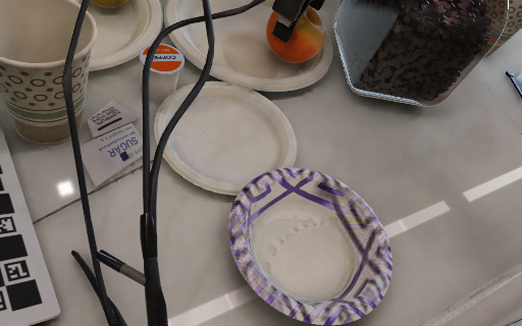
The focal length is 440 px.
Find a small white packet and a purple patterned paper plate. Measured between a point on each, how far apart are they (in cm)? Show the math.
Small white packet: at (112, 111), depth ≈ 44.0 cm
Purple patterned paper plate: at (289, 216), depth ≈ 43.1 cm
Offset across the image ≈ 20.6 cm
Depth offset = 44.0 − 43.1 = 0.9 cm
Distance = √(offset across the image² + depth offset²) = √(20.6² + 0.9²) = 20.6 cm
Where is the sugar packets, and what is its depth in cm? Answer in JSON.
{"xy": [96, 152], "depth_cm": 40.7}
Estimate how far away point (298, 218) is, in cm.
43.2
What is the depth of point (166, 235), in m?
0.384
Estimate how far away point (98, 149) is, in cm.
40.9
